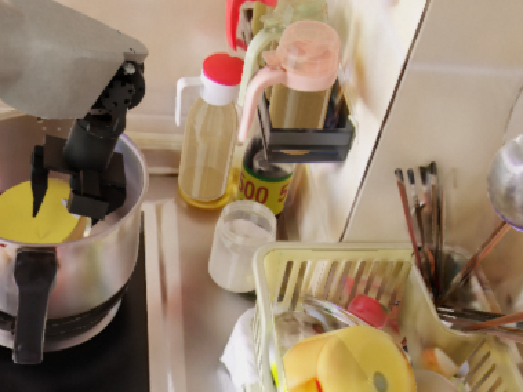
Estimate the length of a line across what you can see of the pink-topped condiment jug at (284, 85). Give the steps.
True span ≈ 9.8 cm
Edge pixels: (251, 76), (329, 97)
Span in the image = √((329 - 251)² + (97 - 76)²) = 81 px
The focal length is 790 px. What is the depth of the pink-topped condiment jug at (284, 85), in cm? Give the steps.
Distance from the camera = focal length × true span / span in the image = 790 × 9.8 / 81 = 95.6 cm
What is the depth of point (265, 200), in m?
1.176
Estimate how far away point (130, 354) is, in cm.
106.9
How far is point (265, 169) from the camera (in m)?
1.134
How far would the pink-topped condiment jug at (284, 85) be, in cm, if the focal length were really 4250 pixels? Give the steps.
Distance from the camera = focal length × true span / span in the image = 4250 × 9.8 / 81 = 514.2 cm
